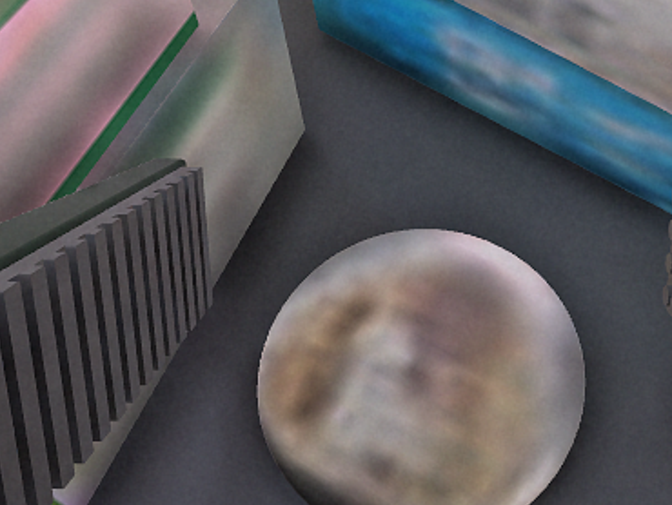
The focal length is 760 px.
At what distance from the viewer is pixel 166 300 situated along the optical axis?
0.102 meters

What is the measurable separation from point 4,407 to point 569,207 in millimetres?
125

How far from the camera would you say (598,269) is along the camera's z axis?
152mm

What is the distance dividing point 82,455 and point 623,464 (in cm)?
9.3

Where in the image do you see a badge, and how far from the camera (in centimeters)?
[378, 340], 14.0 centimeters

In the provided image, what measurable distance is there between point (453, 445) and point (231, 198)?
0.065 m

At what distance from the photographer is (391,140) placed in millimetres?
177

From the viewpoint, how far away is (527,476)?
12.5cm

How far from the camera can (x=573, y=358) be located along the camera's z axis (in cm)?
13.4

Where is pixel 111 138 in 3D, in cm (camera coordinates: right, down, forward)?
(-3.4, -1.7, 12.0)

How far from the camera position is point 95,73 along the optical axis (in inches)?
4.43

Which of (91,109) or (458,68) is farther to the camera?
(458,68)

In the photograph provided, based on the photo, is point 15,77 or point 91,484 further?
point 91,484

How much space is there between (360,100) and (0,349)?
0.429ft

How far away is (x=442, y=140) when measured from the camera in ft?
0.577

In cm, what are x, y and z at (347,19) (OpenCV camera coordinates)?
(0.3, -5.7, 18.6)

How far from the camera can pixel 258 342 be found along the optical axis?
6.00 inches

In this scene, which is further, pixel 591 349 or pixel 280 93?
pixel 280 93
